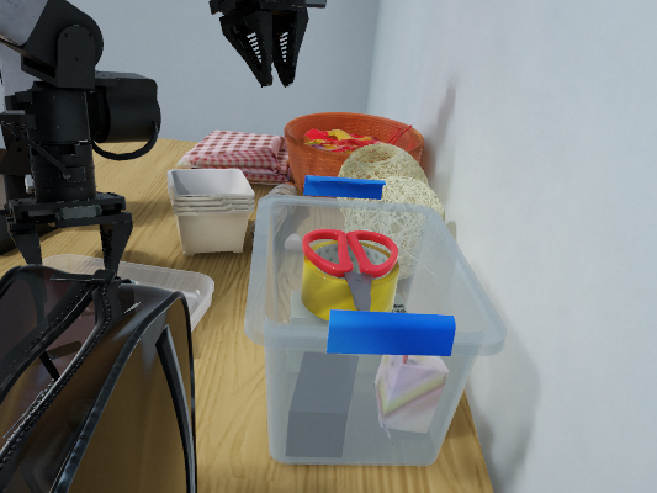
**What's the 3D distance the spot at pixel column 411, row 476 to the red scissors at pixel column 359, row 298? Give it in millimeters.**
146 mm.

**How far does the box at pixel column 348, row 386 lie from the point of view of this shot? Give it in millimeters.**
428 mm.

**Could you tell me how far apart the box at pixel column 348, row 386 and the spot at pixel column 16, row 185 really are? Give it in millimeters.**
547 mm.

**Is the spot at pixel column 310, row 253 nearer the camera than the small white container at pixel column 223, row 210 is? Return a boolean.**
True

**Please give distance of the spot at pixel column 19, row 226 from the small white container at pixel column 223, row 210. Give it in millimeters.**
236 mm.

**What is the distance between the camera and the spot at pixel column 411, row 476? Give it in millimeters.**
472 mm.

